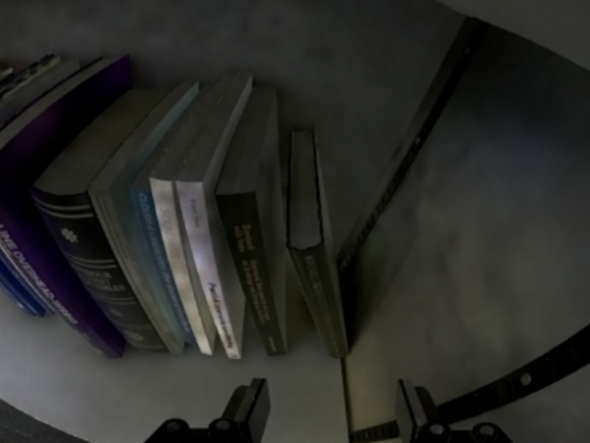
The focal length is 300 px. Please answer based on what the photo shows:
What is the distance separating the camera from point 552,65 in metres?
0.111

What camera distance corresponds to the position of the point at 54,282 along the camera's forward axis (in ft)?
0.559

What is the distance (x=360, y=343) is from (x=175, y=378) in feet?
0.686

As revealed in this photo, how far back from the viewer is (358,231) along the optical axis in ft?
1.251

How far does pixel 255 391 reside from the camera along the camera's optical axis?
0.402 ft

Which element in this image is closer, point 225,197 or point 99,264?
point 225,197

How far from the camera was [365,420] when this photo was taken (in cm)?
26.0

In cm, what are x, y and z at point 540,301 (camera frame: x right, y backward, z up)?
(12.3, -11.1, -4.4)

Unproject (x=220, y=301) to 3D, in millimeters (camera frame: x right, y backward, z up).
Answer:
(-57, -215, -60)

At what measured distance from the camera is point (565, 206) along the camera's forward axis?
0.105m

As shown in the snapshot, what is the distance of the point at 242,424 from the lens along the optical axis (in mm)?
100

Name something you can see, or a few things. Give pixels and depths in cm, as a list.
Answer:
- thick black book (129, 106): 21.1 cm
- blue book (27, 309): 24.5 cm
- pale grey booklet (138, 264): 18.4 cm

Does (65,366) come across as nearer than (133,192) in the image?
No

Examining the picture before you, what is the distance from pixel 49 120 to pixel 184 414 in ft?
0.942

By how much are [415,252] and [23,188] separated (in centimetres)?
30.1

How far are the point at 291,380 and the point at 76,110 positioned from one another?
334mm

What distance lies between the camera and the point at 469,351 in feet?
0.509

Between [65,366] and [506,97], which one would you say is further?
[65,366]
